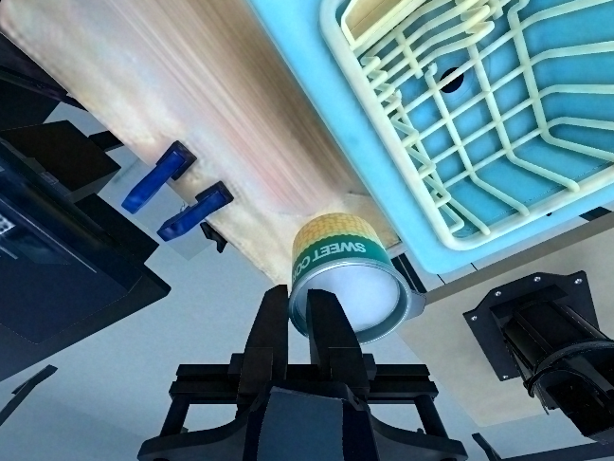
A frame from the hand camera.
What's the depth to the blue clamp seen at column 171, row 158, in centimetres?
21.2 centimetres
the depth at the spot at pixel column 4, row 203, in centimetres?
30.2 centimetres
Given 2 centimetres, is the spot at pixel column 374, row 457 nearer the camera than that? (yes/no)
no
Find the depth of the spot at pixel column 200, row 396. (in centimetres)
9.0 centimetres
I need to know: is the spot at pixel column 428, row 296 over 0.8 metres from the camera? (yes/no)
no
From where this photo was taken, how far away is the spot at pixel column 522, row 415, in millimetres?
579 millimetres
